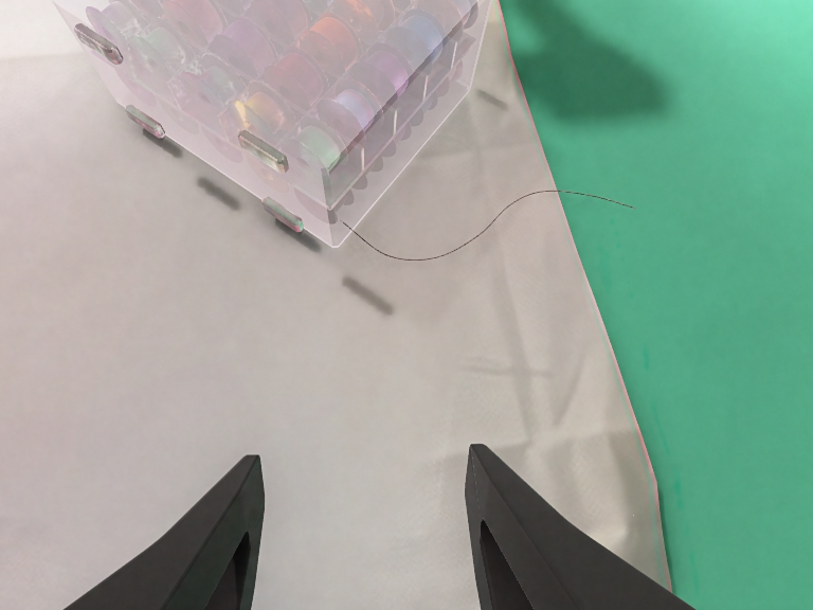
Input: find the forward offset of the spot at column 634, row 366 from the fingertips along the tool axis
Output: ~7.6 centimetres.
Input: find the forward offset of the spot at column 808, row 549 from the fingertips along the tool axis
Output: ~3.1 centimetres.
Input: In image terms, is the spot at column 808, row 549 left of the end effector? (yes/no)
Output: No.
Input: Is the spot at column 808, row 549 higher or lower than the gripper's aim point in the wrist camera, and by what distance?
Output: Down 6.9 centimetres.
Input: Is the spot at column 634, row 366 positioned to the left or right of the gripper in this frame?
Output: Right.
